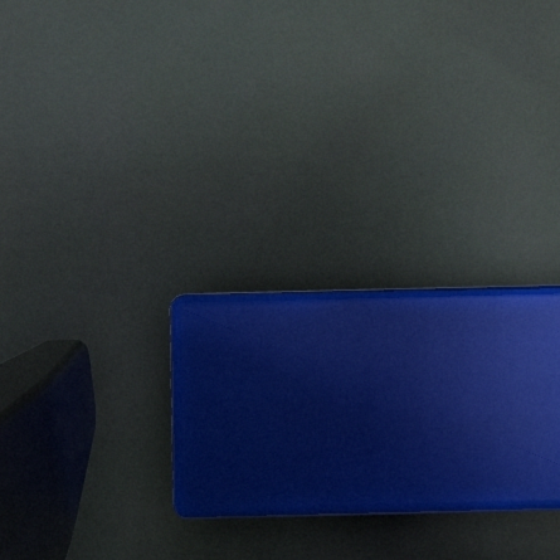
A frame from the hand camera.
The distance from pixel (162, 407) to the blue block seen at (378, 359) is 3.3 centimeters.
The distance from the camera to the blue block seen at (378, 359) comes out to 11.9 centimeters.
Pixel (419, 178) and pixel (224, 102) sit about 2.8 centimeters from each other.
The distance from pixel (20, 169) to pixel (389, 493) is 6.5 centimeters.
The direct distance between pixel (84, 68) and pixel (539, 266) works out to 6.6 centimeters.
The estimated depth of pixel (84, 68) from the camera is 13.8 centimeters.
